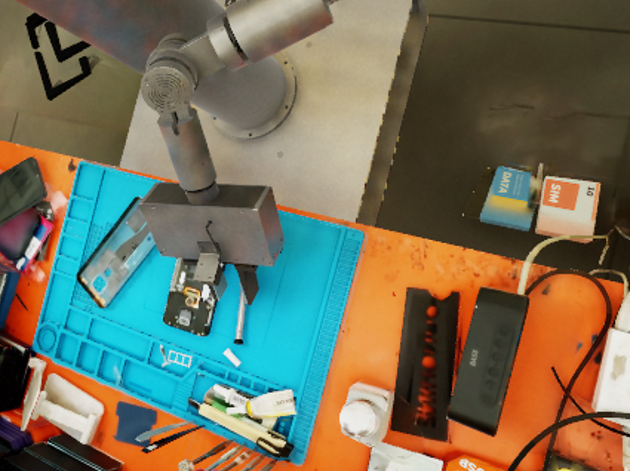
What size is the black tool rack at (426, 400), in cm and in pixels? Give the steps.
Actual size: about 16.2 cm
Edge pixels: (418, 436), (434, 296)
Size in pixels = sqrt((434 - 418)^2 + (436 - 296)^2) = 141 px
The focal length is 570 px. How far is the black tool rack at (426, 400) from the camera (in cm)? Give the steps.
Depth = focal length * actual size / size in pixels = 570 * 16.2 / 141 = 65.5 cm
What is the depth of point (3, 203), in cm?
92.5
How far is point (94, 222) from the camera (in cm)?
87.3
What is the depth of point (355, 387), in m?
0.650
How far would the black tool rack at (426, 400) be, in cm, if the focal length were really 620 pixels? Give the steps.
Depth = focal length * actual size / size in pixels = 620 * 16.2 / 141 = 71.2 cm
